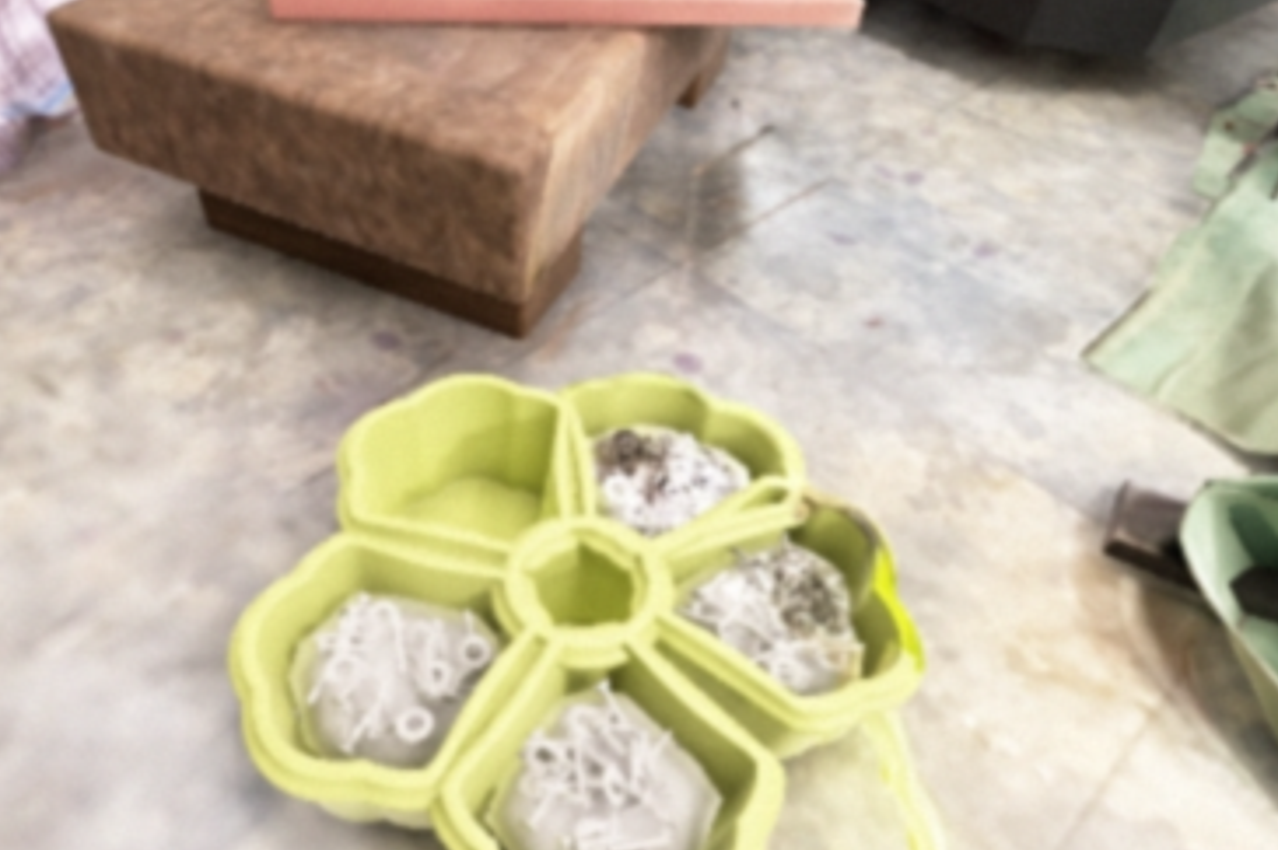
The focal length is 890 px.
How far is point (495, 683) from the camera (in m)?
0.278
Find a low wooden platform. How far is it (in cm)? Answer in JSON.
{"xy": [498, 187], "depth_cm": 34.7}
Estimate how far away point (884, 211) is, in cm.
57.1
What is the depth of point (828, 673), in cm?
30.9
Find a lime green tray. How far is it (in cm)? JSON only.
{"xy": [488, 449], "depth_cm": 39.1}
